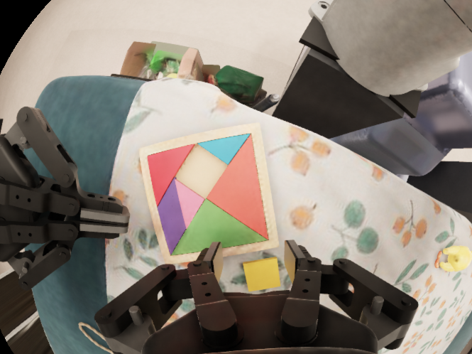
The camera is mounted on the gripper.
* **the yellow block width, estimated:** 1.4 inches.
* **the yellow block depth (from camera):** 7.9 inches.
